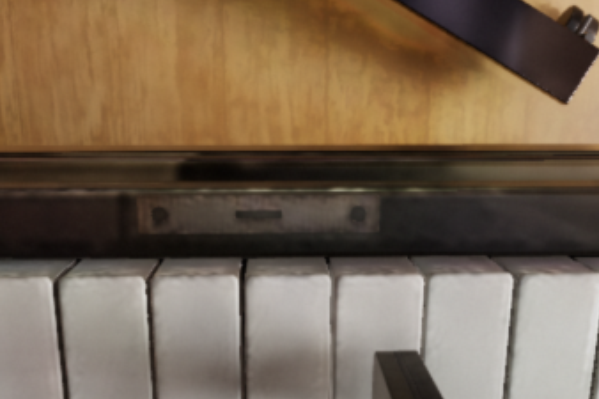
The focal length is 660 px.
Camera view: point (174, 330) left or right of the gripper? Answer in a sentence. Horizontally, point (174, 330) is offset from the gripper to the left.
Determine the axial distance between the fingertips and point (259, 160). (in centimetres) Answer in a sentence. The along-axis distance from the fingertips to point (259, 160) works out to 4.5 cm.
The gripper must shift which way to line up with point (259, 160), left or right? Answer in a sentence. Relative to the end effector, point (259, 160) falls on the left.
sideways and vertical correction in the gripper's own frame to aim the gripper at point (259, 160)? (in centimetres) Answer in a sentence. To center point (259, 160) on the tool axis, the gripper moves 3.5 cm left and 5.4 cm up.
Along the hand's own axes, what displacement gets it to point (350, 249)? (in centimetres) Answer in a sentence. The TCP reaches point (350, 249) after a tool-frame translation of 0.9 cm left, 3.1 cm up and 2.4 cm forward.
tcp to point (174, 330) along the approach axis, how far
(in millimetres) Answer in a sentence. Measured along the approach axis, the fingertips are short of point (174, 330) by 6 mm.
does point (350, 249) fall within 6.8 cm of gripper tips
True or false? True.
